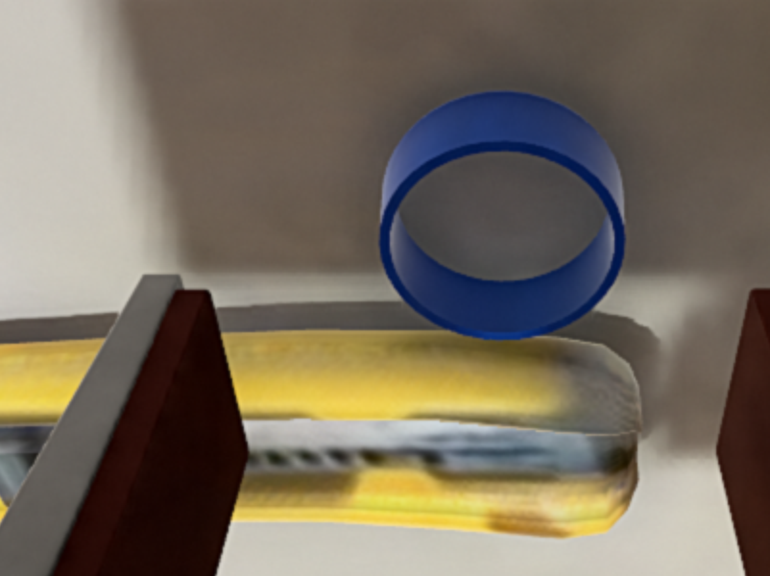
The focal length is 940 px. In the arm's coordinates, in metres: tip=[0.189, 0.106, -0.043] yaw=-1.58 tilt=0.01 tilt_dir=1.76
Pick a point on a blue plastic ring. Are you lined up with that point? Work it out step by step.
Blue plastic ring: at (477, 296)
Spot straight below the gripper: (489, 162)
Gap right in the picture ≈ -0.002 m
Gap up in the picture ≈ -0.019 m
Picture right, in the arm's axes = (cos(yaw), sin(yaw)) = (cos(-1.58), sin(-1.58)) = (-0.009, -1.000)
Picture up, in the arm's axes = (-sin(yaw), cos(yaw)) = (1.000, -0.009)
Move = gap right * picture right + gap up * picture up = -0.002 * (-0.009, -1.000) + (-0.019) * (1.000, -0.009) = (-0.019, 0.002) m
New position = tip + move = (0.189, 0.106) + (-0.019, 0.002) = (0.170, 0.108) m
Length of the move = sqrt((-0.019)^2 + 0.002^2) = 0.019 m
Lined up (within 0.02 m)? 0.019 < 0.02, so yes
